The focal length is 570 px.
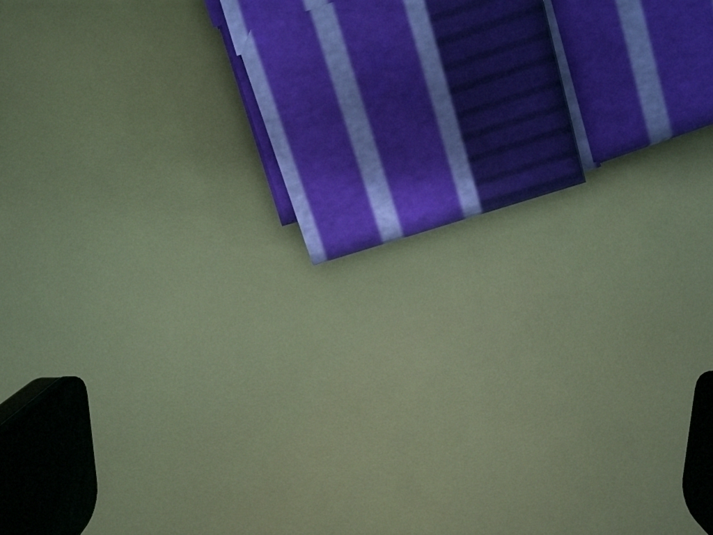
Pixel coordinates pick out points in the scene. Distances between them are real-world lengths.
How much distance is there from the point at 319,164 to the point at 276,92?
2.4 centimetres

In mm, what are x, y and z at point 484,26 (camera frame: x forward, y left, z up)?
(164, -37, 69)

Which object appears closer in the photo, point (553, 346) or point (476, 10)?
point (476, 10)

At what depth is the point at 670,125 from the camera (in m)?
0.174

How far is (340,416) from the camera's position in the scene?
8.37 inches

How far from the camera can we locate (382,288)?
0.201 m

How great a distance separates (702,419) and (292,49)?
0.140m

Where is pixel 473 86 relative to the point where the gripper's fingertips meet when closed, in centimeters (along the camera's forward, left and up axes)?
(7.2, -3.0, 7.5)

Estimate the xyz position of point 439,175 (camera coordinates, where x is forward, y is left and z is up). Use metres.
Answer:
(0.174, -0.025, 0.028)

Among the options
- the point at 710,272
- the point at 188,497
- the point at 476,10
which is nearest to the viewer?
the point at 476,10

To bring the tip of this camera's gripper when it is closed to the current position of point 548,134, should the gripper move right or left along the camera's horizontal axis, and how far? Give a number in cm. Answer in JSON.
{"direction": "right", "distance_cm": 5.2}

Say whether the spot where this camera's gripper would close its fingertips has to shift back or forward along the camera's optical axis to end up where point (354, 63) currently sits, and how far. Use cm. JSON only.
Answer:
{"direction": "forward", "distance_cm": 7.2}

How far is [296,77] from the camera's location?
16.9 cm

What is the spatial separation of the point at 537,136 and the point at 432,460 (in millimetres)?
122

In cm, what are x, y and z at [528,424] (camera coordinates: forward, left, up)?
(20.9, -6.3, -5.7)

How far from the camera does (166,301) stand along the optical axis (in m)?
0.207

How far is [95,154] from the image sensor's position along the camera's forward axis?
19.6 centimetres

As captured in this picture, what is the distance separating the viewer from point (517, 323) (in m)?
0.201

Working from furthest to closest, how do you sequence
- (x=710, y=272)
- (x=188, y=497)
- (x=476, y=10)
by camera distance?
1. (x=188, y=497)
2. (x=710, y=272)
3. (x=476, y=10)

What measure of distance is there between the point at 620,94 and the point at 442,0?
6.0 cm

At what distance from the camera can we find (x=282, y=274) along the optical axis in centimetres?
20.2

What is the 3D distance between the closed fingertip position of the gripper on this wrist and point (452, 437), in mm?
127

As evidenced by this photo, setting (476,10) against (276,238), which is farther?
(276,238)

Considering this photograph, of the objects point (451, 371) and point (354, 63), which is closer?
point (354, 63)

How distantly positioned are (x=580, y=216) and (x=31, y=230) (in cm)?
19.1

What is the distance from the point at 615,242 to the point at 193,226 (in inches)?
5.67

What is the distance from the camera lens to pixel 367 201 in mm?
177
